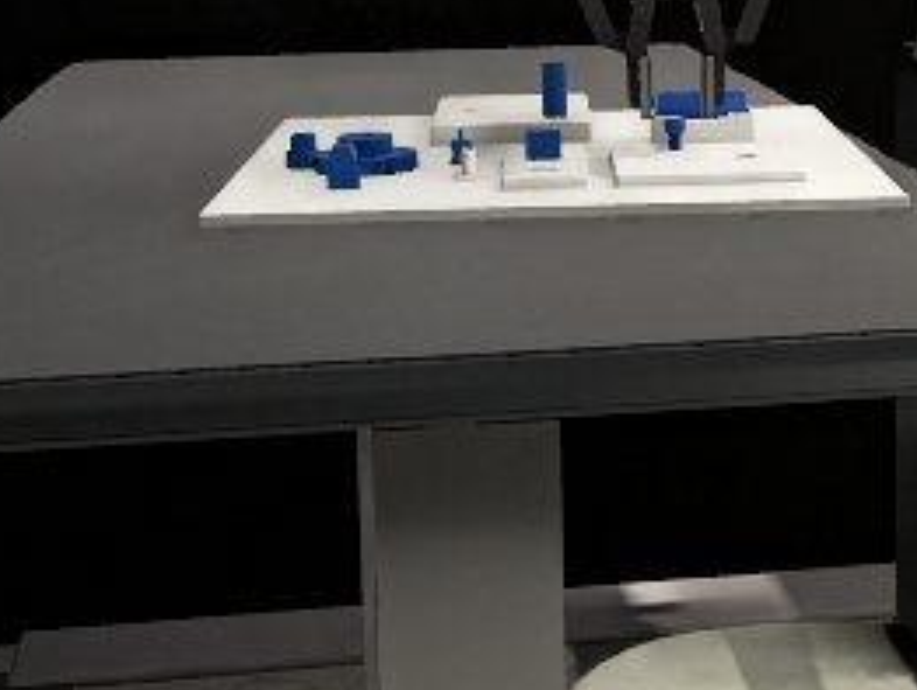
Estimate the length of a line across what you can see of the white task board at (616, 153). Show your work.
True span ≈ 38.4 cm
Endpoints: (245, 163), (857, 147)
Apparent span = √((857 − 245)² + (163 − 147)²) = 612 px
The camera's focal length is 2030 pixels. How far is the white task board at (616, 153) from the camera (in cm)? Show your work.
Depth = focal length × true span / apparent span = 2030 × 38.4 / 612 = 127.4 cm
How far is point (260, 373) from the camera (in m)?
0.794
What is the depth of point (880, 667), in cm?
175.0
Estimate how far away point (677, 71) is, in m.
1.782
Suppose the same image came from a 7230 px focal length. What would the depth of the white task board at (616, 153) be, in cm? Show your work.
Depth = focal length × true span / apparent span = 7230 × 38.4 / 612 = 453.6 cm
